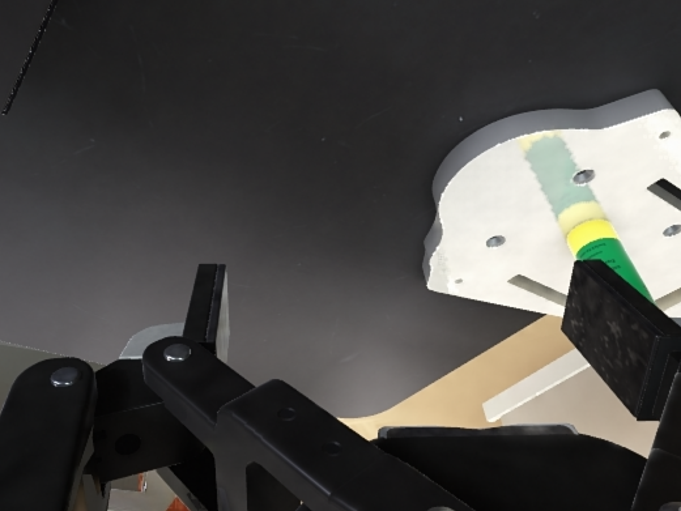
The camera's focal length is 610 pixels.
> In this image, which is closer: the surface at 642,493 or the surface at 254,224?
The surface at 642,493, I think.
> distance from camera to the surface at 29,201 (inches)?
The depth is 14.4 inches.
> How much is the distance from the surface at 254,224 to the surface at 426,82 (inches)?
Best guess: 5.8 inches.
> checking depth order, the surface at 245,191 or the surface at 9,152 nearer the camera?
The surface at 9,152 is closer.
